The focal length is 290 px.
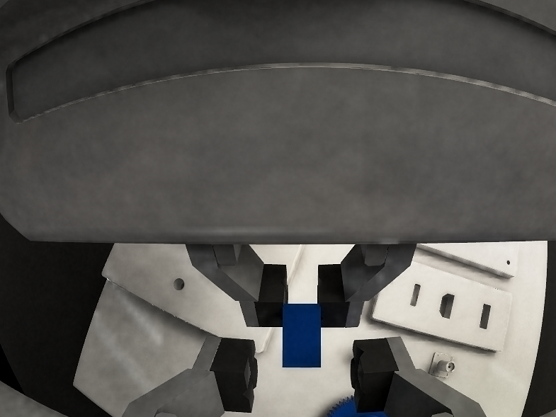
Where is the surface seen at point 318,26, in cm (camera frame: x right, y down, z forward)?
(0.6, -3.0, 4.1)

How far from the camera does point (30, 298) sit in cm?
22.8

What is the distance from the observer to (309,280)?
206 millimetres

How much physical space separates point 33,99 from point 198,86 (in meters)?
0.046

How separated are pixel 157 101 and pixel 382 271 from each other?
0.227ft

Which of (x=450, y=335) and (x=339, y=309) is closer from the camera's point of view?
(x=339, y=309)

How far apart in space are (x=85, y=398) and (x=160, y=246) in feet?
0.547

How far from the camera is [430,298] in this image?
0.182 meters

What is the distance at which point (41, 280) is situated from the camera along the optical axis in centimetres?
23.5

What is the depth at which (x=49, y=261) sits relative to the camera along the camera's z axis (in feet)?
0.797

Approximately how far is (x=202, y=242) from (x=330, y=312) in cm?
4.9

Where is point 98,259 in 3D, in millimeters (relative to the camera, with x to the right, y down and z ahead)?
(-174, 45, 238)

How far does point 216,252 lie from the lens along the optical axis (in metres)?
0.076

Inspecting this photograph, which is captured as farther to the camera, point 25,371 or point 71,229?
point 25,371

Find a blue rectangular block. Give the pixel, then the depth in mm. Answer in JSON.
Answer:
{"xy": [304, 352], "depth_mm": 82}

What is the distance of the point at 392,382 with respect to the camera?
0.061 m

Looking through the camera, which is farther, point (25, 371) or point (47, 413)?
point (25, 371)

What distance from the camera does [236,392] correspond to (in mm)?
67
